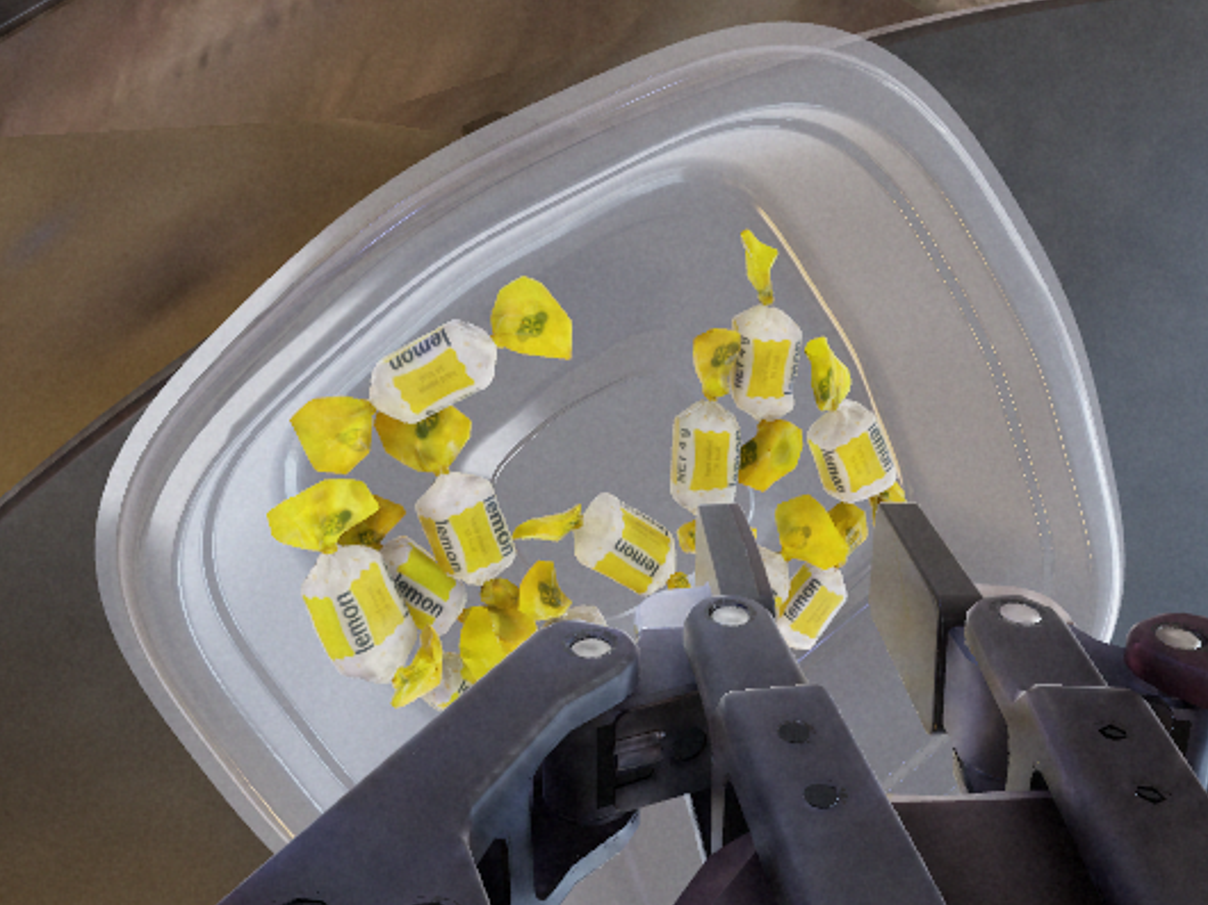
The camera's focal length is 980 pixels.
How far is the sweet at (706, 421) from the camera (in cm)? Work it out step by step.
Real span ~ 1.4 cm
Edge pixels: (675, 421), (738, 421)
Span in pixels = 738 - 675 = 63 px
Distance = focal length * real span / span in pixels = 980 * 1.4 / 63 = 21.8 cm
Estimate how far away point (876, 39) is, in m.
0.210
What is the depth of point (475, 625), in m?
0.214
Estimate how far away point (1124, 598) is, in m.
0.282
